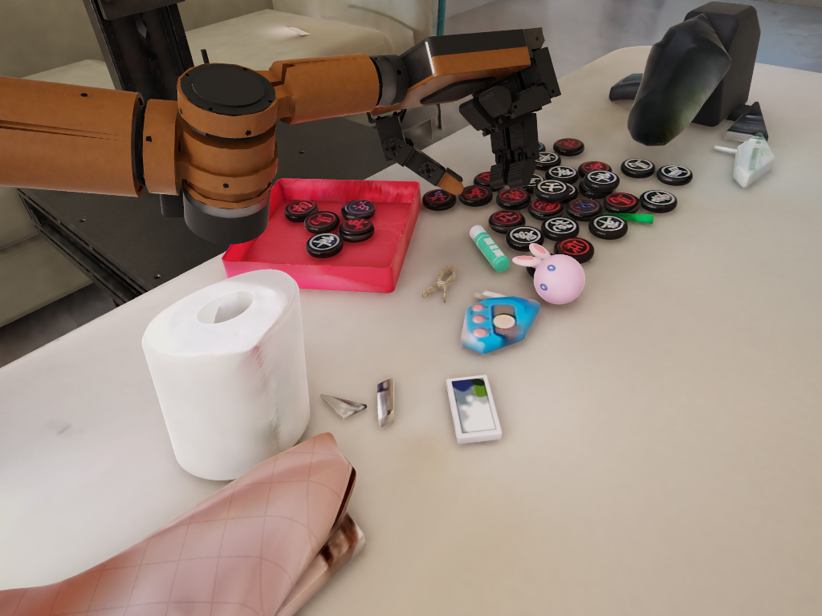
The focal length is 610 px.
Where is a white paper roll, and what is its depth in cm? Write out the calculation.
Pixel: (241, 404)
Opposite edges: (158, 400), (304, 356)
Span in pixels = sqrt((304 - 158)^2 + (400 - 356)^2) = 152 px
Real span: about 11.1 cm
Depth = focal length * real span / span in pixels = 610 * 11.1 / 152 = 44.5 cm
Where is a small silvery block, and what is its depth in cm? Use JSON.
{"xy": [388, 394], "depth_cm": 53.6}
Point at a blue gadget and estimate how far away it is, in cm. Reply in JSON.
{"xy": [512, 322], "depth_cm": 59.1}
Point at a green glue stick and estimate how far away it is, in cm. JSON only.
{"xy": [482, 240], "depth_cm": 70.7}
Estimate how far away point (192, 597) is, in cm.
35.7
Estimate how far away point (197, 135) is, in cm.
49.1
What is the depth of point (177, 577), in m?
0.365
